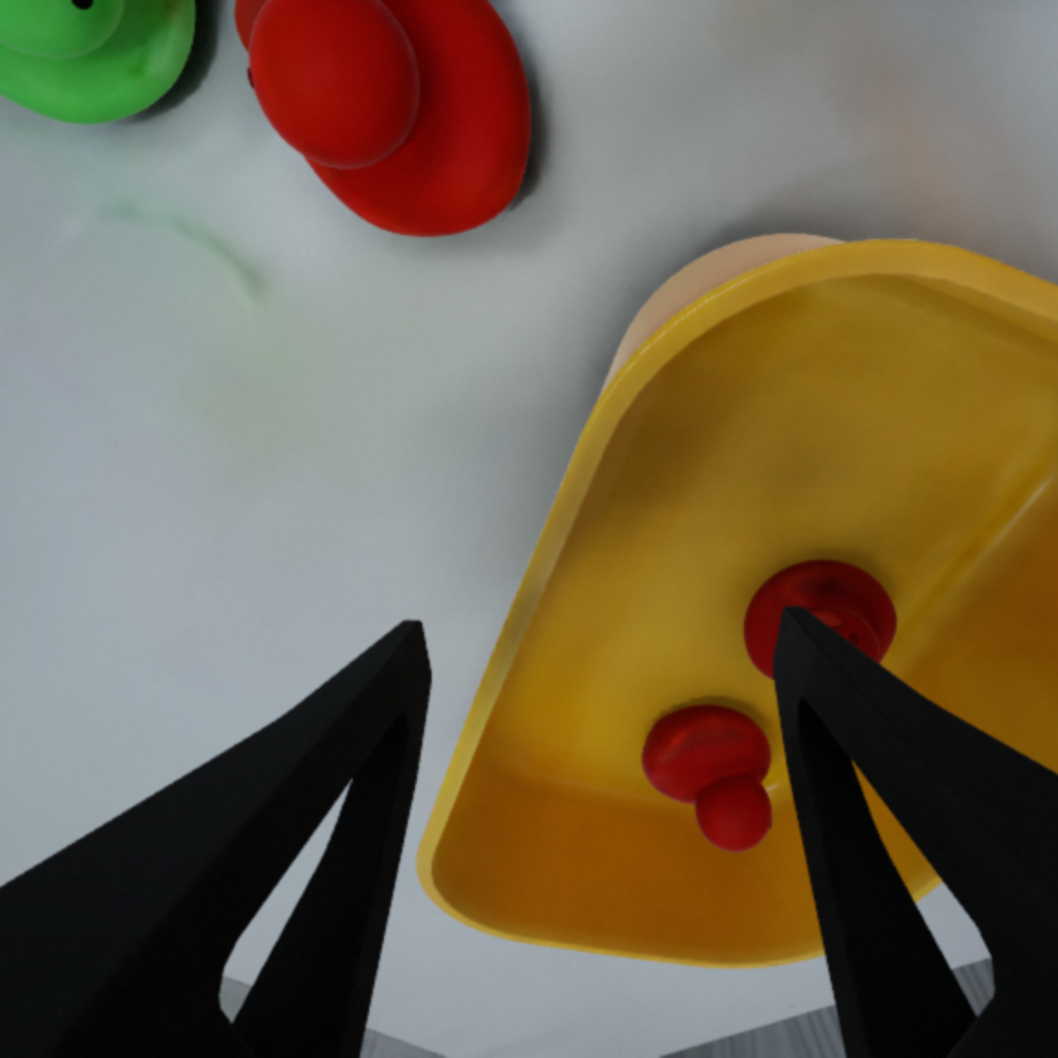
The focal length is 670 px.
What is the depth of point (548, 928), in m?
0.237
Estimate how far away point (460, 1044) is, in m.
0.461
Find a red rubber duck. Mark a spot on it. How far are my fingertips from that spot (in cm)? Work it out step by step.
Where the fingertips would meet: pixel (600, 641), depth ≈ 11.5 cm
Red rubber duck: pixel (719, 746), depth ≈ 24.2 cm
Ahead = object depth - fingertip depth = 24.2 - 11.5 = 12.7 cm
Right of the fingertips ≈ 4.4 cm
Down from the fingertips ≈ 5.9 cm
Total distance = √(ahead² + right² + down²) = √(12.7² + 4.4² + 5.9²) = 14.7 cm
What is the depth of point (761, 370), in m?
0.180
